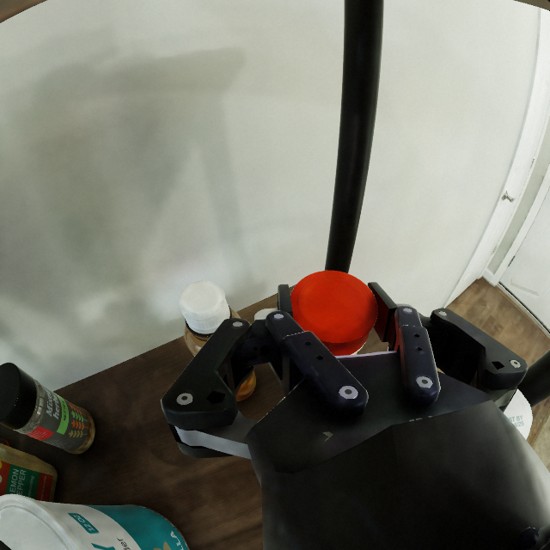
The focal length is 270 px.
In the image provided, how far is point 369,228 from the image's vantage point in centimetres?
54.5

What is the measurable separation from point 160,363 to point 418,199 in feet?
2.093

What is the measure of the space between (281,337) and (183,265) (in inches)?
11.86

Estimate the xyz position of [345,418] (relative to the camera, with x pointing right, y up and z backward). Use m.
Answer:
(0.020, -0.041, -0.068)

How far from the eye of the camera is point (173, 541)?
0.422ft

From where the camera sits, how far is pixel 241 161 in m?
0.316

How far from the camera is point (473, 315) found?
1558 mm

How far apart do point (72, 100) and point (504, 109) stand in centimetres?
108.4

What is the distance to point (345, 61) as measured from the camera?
15.0 cm

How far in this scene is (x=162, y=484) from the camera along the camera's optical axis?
183mm

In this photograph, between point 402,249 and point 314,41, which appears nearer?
point 314,41

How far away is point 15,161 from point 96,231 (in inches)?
5.32

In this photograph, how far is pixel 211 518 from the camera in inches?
6.44

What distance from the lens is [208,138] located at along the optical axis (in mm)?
276

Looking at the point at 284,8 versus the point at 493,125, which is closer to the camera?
the point at 284,8

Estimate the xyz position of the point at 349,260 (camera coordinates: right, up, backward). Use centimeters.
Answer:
(8.2, 1.6, -29.0)

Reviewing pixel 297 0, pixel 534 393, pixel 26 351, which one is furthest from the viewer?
pixel 26 351
